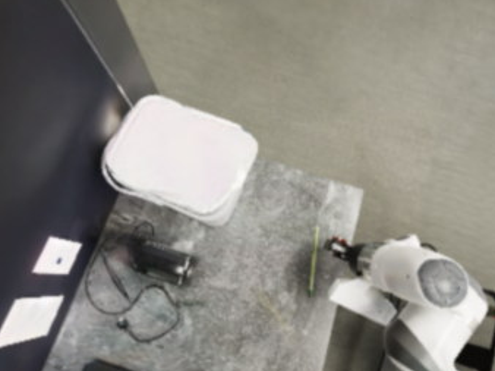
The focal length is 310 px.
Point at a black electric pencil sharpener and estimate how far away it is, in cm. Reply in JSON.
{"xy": [166, 263], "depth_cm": 68.0}
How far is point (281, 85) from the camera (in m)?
1.905
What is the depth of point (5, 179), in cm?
46.2
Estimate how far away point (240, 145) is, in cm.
57.6
